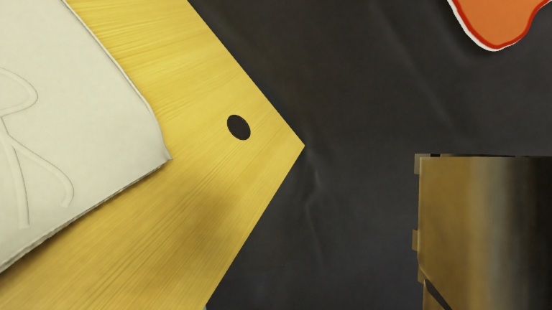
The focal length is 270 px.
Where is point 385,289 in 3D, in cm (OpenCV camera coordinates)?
(22.8, 28.0, 56.1)

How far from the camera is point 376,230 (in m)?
0.59

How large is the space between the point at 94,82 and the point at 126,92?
0.138 feet

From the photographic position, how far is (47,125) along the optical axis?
0.32 meters

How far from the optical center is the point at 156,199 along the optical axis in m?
0.38

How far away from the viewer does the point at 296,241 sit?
2.519ft

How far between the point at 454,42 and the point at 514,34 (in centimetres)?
6.5

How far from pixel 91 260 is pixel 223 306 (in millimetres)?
887

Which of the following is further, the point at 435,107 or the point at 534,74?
the point at 435,107

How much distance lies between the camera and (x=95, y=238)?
314 millimetres

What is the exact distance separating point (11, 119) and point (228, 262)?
32.3 centimetres

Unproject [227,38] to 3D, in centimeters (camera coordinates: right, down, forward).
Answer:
(-11.4, -27.5, 63.5)

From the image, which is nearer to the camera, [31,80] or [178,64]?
[31,80]

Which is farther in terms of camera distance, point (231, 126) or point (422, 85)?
point (231, 126)

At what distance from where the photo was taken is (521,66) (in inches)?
14.36

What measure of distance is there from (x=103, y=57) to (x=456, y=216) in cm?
49.6

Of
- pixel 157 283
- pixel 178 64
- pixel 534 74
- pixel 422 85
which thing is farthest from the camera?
pixel 178 64

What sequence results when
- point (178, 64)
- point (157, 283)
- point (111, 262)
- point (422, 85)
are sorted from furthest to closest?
point (178, 64)
point (422, 85)
point (157, 283)
point (111, 262)

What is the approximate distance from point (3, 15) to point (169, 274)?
391 millimetres

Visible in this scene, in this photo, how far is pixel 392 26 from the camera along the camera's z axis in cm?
41.6

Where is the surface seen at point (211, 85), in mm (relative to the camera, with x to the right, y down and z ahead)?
(-133, -145, 556)

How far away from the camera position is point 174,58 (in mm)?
516

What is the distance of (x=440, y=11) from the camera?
37.4cm
